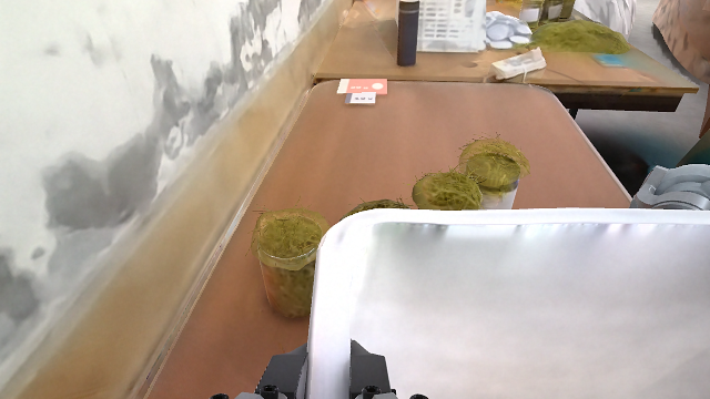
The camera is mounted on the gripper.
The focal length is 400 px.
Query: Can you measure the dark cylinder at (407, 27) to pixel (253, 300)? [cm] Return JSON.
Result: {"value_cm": 106.7}
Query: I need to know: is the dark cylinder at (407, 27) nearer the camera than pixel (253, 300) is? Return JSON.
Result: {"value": false}
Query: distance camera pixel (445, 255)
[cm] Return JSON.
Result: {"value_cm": 22.8}
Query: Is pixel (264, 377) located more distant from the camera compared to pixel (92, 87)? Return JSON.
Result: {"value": false}
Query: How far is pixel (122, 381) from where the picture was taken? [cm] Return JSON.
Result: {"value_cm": 47.0}
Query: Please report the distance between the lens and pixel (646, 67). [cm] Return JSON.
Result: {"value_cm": 133.9}
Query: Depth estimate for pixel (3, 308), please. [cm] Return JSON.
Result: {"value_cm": 32.7}
